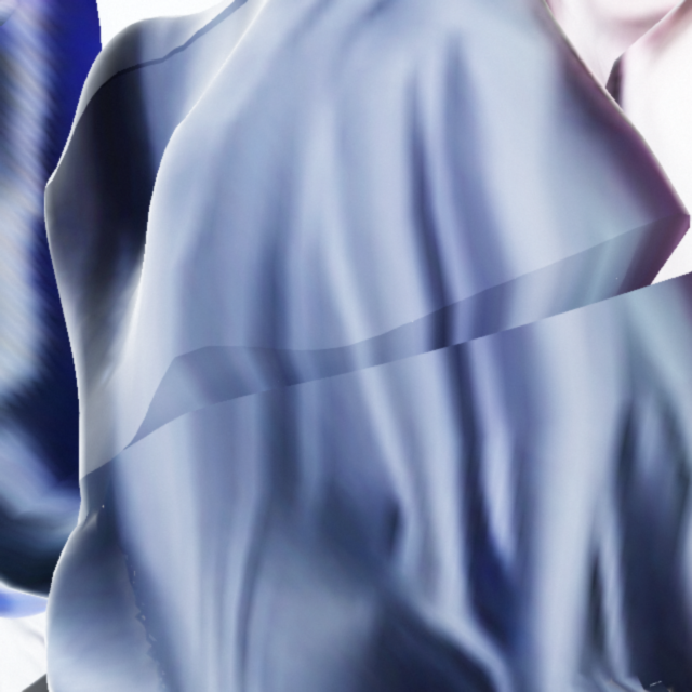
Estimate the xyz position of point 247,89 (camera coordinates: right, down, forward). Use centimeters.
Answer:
(-1.2, -3.1, 8.3)

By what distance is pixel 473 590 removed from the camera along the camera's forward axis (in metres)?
0.076

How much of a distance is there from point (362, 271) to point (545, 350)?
0.022 m

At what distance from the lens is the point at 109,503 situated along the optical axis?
8.3 cm

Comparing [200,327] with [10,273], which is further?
[10,273]

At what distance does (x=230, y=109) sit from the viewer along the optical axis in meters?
0.083

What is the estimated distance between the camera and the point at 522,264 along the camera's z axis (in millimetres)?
74

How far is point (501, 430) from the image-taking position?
0.242 ft

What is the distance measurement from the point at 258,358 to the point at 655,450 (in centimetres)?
4.4

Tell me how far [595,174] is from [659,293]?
15mm

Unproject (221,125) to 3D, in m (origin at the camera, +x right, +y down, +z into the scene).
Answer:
(-0.015, -0.026, 0.081)

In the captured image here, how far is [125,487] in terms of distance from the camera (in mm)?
82

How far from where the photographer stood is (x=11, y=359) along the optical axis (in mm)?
137

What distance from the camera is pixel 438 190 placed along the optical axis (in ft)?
0.252

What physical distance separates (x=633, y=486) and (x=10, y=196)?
0.427 feet

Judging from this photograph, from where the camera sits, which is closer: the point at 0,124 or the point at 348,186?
the point at 348,186

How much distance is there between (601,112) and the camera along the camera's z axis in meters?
0.077

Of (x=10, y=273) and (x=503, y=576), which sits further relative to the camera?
(x=10, y=273)

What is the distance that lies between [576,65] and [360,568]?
0.205ft

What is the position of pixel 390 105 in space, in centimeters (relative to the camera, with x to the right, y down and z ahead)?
(0.5, -2.8, 7.8)

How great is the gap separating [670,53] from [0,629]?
0.642ft
